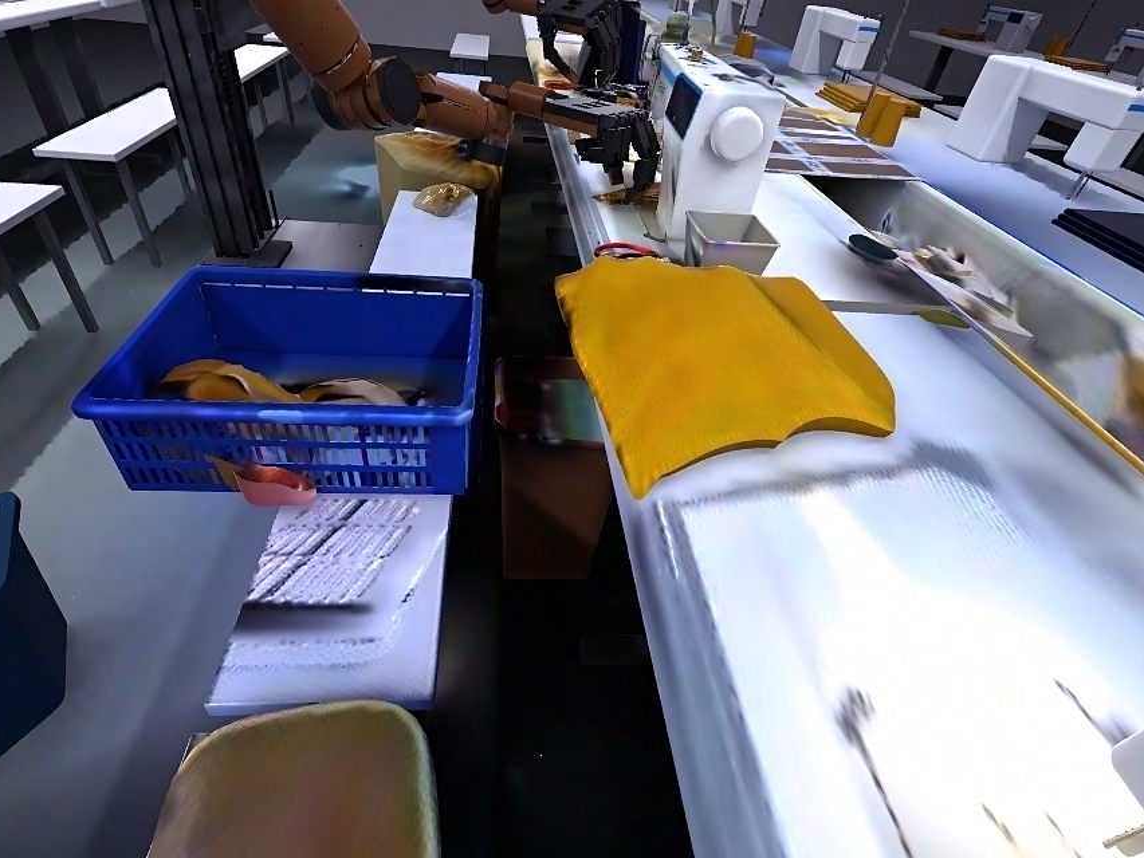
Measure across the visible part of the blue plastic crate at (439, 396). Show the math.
True size ~ 54.5 cm
Edges: (92, 377), (484, 382)
Size in pixels = sqrt((484 - 92)**2 + (382 - 377)**2) = 392 px
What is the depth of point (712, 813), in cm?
36.6
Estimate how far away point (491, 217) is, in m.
2.145
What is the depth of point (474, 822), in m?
0.985
